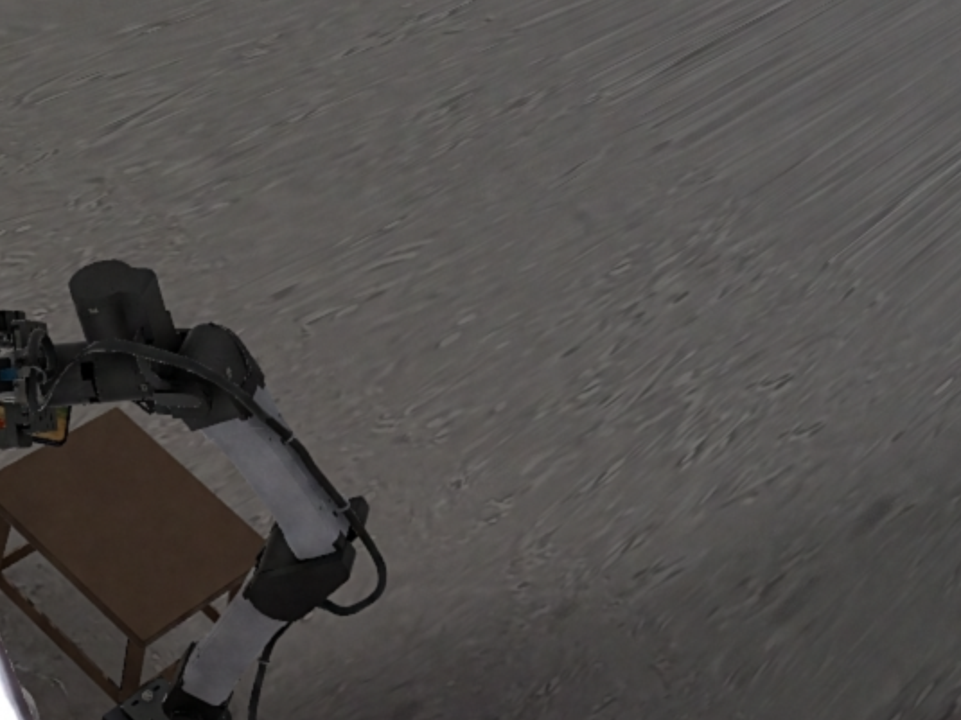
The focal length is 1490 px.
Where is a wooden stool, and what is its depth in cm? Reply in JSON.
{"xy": [79, 514], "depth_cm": 206.2}
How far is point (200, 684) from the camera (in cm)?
163.0
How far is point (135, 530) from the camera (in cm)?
207.0
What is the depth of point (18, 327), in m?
1.35
